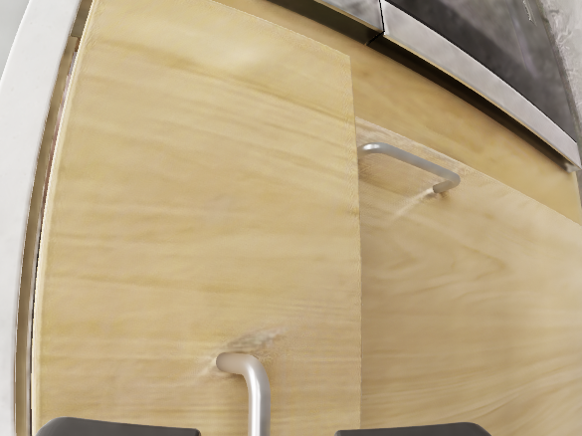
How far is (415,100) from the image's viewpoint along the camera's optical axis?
388 millimetres

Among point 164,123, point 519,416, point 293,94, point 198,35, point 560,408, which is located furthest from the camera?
point 560,408

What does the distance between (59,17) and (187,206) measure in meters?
0.14

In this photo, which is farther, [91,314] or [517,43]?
[517,43]

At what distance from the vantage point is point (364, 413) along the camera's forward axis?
0.27 metres

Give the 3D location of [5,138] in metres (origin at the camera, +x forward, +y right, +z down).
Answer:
(0.173, -0.134, -0.041)

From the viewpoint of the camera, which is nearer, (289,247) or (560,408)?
(289,247)

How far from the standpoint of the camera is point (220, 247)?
176 millimetres

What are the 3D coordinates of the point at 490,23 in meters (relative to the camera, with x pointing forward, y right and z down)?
(0.495, 0.262, -0.260)

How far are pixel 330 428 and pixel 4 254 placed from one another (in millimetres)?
170

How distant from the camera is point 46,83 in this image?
190mm

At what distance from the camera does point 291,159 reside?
0.21 meters

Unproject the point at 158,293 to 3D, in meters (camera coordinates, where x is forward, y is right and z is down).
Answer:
(0.157, -0.050, 0.028)

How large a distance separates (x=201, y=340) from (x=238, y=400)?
2.9 centimetres

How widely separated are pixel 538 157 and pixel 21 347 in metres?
0.61

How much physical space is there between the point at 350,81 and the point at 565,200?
502 millimetres

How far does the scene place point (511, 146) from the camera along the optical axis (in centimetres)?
49.0

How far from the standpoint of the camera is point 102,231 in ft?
0.49

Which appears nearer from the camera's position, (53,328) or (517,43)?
(53,328)

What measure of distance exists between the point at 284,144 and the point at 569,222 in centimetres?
54.7

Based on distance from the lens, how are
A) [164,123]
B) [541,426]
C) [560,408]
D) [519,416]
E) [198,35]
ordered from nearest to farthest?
[164,123] → [198,35] → [519,416] → [541,426] → [560,408]

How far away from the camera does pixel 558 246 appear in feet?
1.69

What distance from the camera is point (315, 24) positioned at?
13.28 inches
